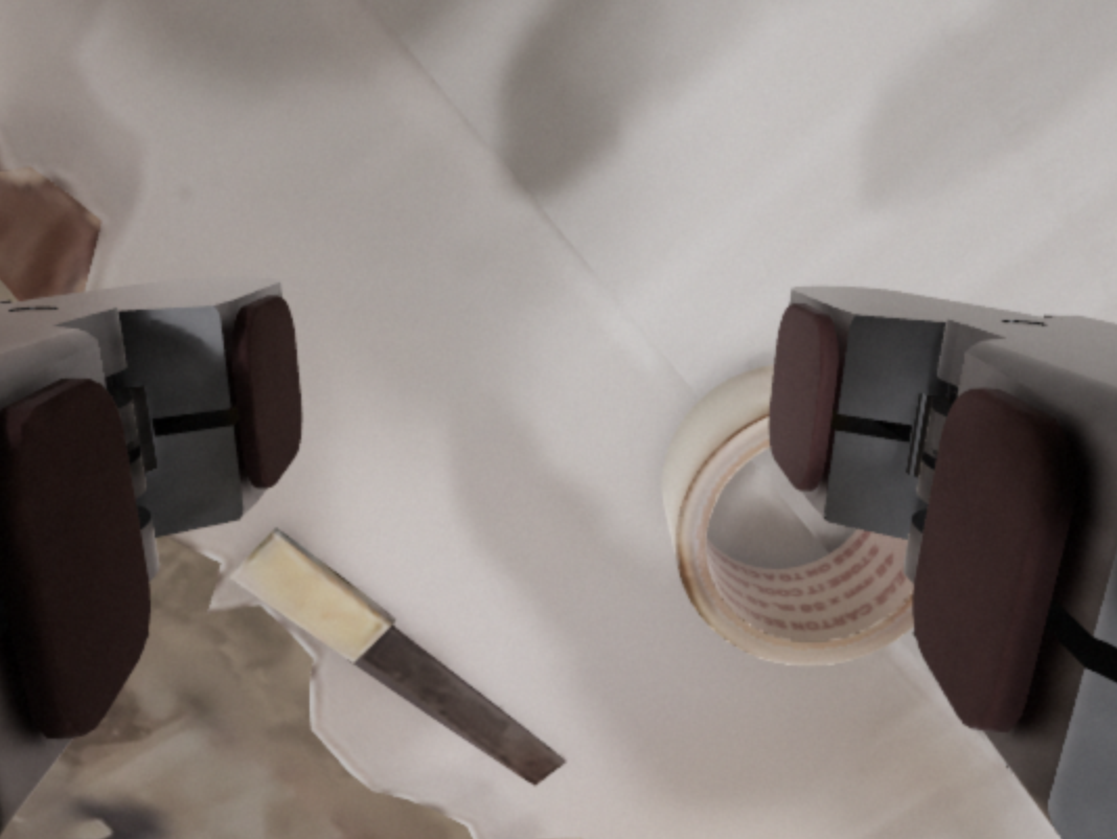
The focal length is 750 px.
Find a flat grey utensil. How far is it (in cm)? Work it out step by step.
Pixel: (465, 710)
Endpoints: (251, 551), (559, 767)
Size in the image = sqrt((559 - 251)^2 + (767 - 551)^2) = 376 px
Actual size: about 15.9 cm
Distance from the camera = focal length * actual size / size in the image = 750 * 15.9 / 376 = 31.7 cm
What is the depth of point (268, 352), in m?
0.12
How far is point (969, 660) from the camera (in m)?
0.07
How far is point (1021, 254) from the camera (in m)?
0.26
